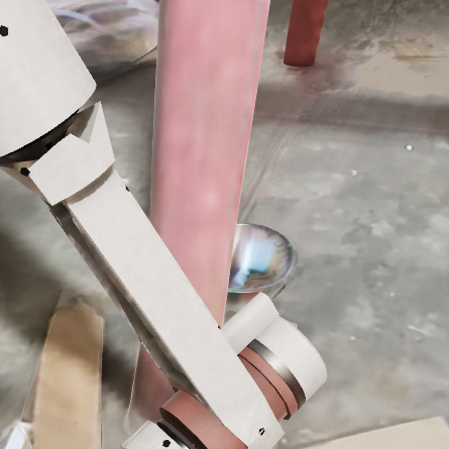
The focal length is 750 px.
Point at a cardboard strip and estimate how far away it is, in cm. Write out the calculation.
Location: (69, 438)
Opposite edges: (26, 403), (101, 415)
Span in pixels = √((101 - 26)² + (415 - 403)²) = 76 px
Real span ≈ 5.5 cm
Depth = focal length · real span / span in pixels = 750 · 5.5 / 76 = 54.3 cm
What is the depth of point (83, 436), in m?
0.507
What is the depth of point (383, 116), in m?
0.910
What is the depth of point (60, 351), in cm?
57.0
